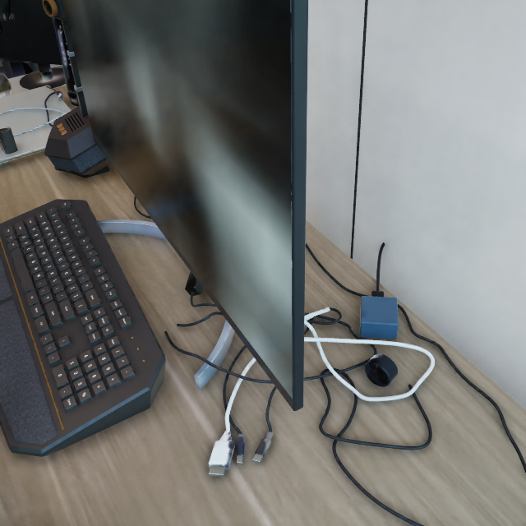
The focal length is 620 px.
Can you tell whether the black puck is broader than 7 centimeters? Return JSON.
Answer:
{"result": false}
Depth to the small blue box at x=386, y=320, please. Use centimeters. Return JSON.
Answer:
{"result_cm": 83.4}
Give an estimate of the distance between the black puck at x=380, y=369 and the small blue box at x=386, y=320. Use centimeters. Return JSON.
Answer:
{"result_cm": 9.1}
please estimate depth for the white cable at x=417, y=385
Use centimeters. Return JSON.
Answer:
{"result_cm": 77.1}
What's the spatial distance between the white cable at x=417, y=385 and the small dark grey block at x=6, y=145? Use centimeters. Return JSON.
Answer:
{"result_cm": 94.1}
